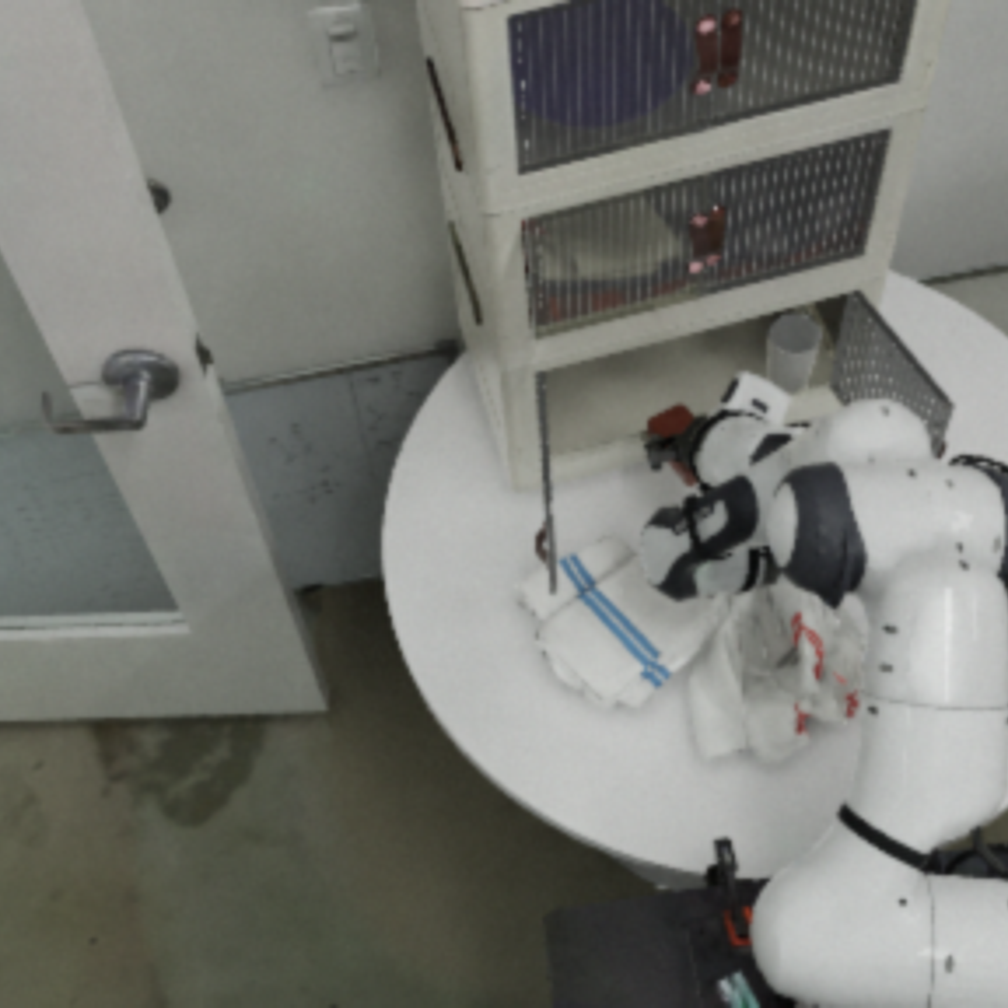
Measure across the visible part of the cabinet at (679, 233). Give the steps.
Physical size ≈ 50.7 cm
Edge pixels: (448, 206), (891, 258)
Size in pixels = √((891 - 448)² + (258 - 206)²) = 446 px
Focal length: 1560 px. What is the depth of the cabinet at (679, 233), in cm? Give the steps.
Depth = focal length · physical size / size in pixels = 1560 · 50.7 / 446 = 177.3 cm
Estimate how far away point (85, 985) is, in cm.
248.6
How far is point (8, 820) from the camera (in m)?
2.65
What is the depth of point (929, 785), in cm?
114.7
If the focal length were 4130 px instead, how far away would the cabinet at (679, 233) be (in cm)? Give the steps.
Depth = focal length · physical size / size in pixels = 4130 · 50.7 / 446 = 469.5 cm
